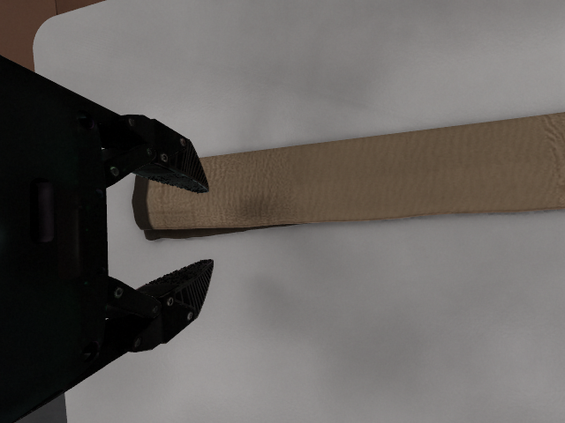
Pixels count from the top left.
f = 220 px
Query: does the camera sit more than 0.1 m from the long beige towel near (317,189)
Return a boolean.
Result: true
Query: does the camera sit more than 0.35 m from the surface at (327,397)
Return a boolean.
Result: false
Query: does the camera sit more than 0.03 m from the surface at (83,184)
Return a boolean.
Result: true
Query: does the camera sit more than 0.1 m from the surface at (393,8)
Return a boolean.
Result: true
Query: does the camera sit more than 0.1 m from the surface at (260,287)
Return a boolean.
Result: true
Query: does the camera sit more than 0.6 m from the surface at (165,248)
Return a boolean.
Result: false
